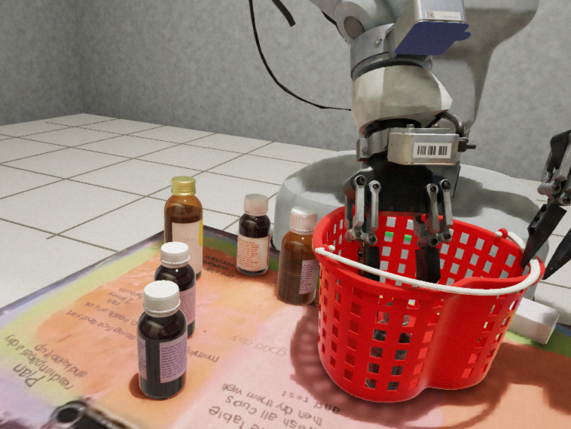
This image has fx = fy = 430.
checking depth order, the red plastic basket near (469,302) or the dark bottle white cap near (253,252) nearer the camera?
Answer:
The red plastic basket.
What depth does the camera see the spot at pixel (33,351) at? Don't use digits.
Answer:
Four hundred three millimetres.
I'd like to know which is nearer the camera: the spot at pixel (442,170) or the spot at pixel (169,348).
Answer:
The spot at pixel (169,348).
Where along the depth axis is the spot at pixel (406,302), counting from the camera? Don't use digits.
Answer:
Three hundred thirty-four millimetres.
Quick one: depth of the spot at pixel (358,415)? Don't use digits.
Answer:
Three hundred seventy-one millimetres.
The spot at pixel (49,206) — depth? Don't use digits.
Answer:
One thousand four hundred thirty-three millimetres.
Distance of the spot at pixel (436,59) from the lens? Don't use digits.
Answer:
Six hundred ninety-one millimetres.
